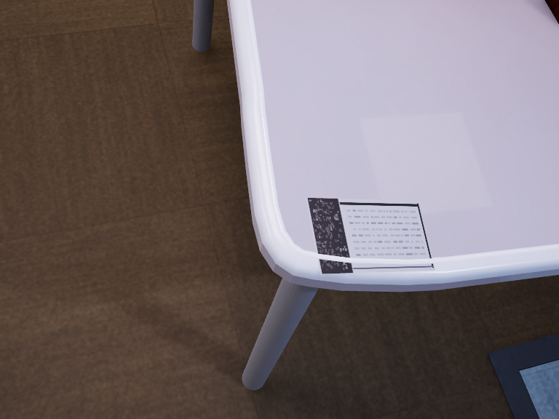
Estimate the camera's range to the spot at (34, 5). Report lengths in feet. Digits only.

5.1

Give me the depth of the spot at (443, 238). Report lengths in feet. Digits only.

1.9

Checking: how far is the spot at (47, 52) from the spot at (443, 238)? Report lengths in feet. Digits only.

3.9

